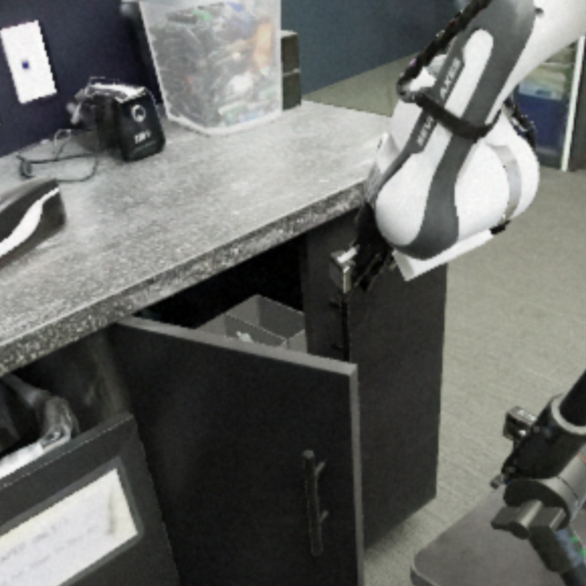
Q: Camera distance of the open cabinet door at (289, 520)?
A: Looks like 2.9 feet.
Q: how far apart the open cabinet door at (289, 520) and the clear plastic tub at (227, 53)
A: Roughly 2.5 feet in a straight line.
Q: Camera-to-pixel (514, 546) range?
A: About 2.0 feet from the camera.
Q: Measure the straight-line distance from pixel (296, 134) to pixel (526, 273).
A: Roughly 5.0 feet in a straight line.
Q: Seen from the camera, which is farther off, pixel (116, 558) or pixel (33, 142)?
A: Pixel (33, 142) is further.
